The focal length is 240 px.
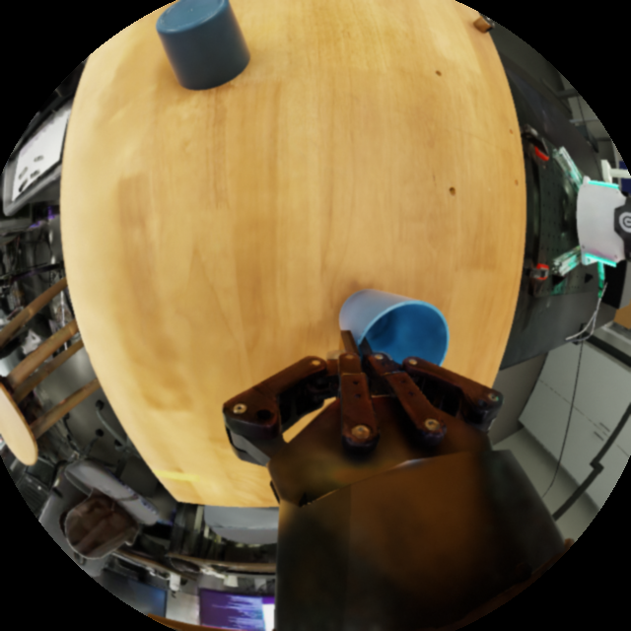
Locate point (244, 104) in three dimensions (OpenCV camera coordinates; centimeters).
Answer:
(-6.4, -19.0, 14.7)

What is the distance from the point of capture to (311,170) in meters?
0.180

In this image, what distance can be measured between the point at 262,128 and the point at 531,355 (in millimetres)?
616

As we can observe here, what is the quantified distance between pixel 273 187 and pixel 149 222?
121 mm

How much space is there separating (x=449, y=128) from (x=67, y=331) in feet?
2.924

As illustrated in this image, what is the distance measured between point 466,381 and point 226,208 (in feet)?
0.700

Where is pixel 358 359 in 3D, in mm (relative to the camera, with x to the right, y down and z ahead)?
(22, 23, 121)

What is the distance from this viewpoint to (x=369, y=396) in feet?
0.281

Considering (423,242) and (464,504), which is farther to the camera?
(423,242)

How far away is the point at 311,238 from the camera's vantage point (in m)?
0.201

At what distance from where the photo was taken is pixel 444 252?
0.729 ft

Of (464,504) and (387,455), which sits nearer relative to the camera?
(464,504)

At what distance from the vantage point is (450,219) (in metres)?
0.210

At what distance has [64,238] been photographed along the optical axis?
15.1 cm

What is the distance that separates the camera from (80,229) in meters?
0.154

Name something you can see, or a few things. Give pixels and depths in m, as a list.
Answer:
- office chair (118, 496): 0.620 m
- stool (65, 335): 0.387 m

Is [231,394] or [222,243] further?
[231,394]

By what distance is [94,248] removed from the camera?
0.544ft
